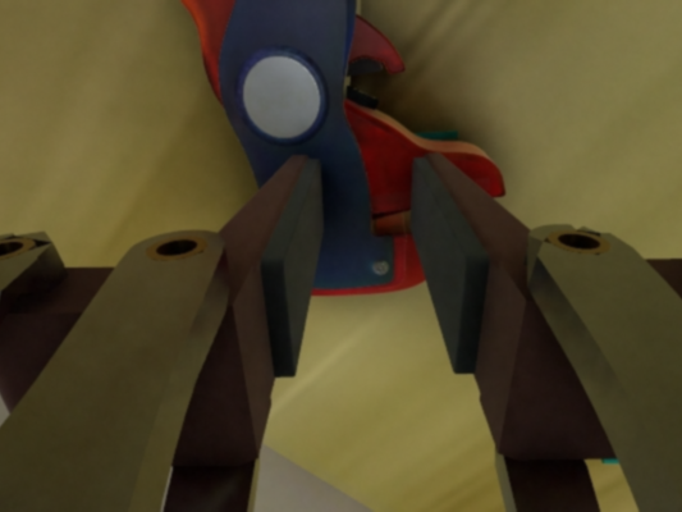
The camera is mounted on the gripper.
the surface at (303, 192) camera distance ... 3 inches
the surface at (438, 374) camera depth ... 7 inches
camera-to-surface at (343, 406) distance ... 7 inches
